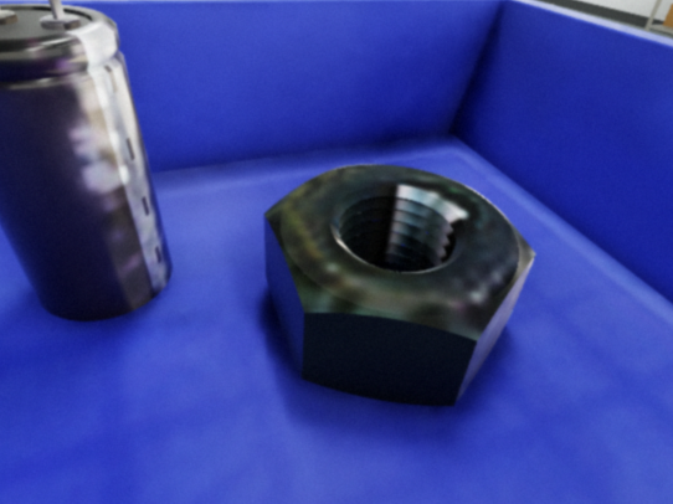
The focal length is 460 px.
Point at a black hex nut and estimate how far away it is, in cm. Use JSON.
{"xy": [417, 211], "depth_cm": 9.7}
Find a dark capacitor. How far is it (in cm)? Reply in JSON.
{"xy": [51, 102], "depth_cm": 6.3}
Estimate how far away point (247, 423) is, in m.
0.074
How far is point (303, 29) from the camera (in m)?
0.131
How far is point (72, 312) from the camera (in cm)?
8.5
